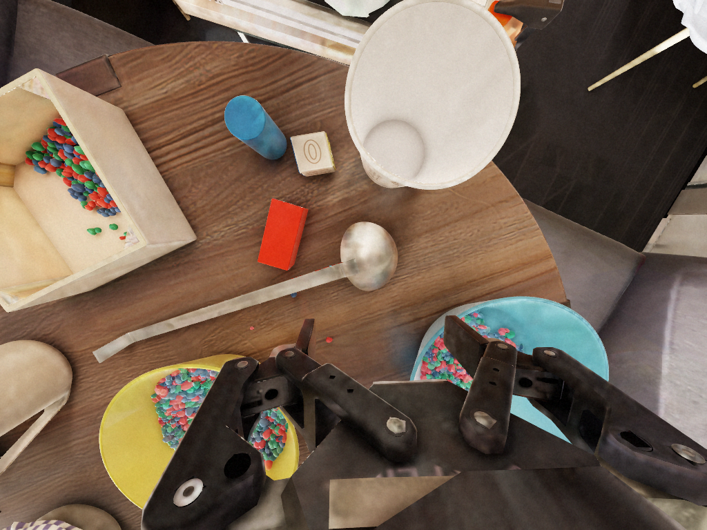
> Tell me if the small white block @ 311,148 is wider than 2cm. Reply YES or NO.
YES.
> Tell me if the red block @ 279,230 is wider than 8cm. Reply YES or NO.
NO.
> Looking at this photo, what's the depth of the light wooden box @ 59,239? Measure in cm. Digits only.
23.2
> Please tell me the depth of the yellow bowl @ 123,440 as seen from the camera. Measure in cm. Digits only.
22.3
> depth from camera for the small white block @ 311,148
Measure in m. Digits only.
0.200
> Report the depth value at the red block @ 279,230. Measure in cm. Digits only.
21.3
